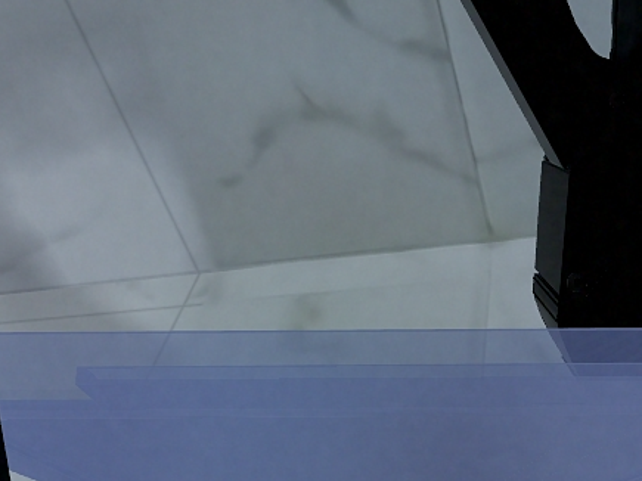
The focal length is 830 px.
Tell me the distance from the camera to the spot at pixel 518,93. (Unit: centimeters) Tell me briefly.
Roughly 19.3 cm from the viewpoint.
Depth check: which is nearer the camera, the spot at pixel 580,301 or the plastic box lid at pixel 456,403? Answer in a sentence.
The nearer one is the plastic box lid at pixel 456,403.
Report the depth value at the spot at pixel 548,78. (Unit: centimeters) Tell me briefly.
Depth: 18.8 cm.
